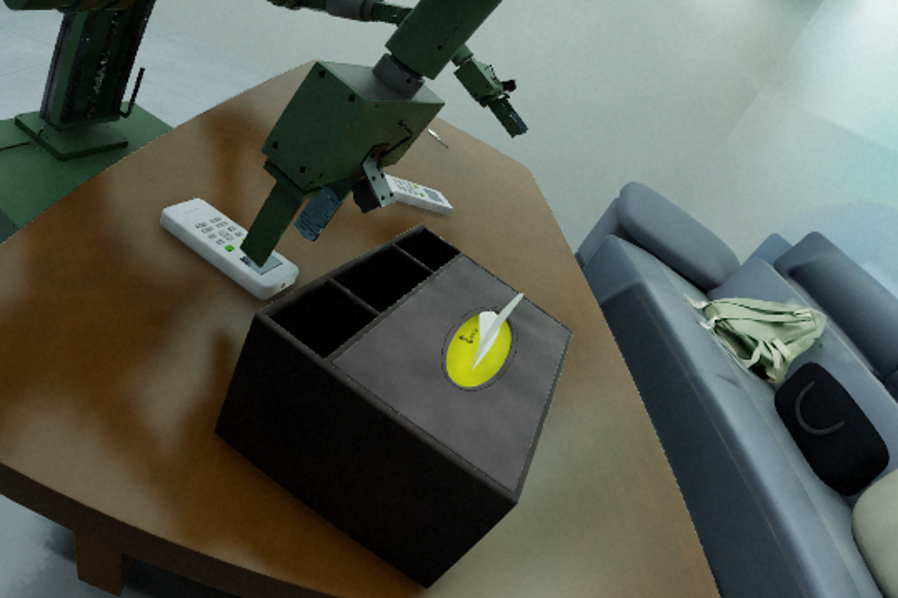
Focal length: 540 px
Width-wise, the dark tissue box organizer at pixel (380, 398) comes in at 16.3 cm.
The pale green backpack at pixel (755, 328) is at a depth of 145.5 cm.
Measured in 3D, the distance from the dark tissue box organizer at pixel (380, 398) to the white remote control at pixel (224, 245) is 25.9 cm.
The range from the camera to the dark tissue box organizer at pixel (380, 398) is 26.1 cm.
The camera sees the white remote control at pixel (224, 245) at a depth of 42.5 cm.
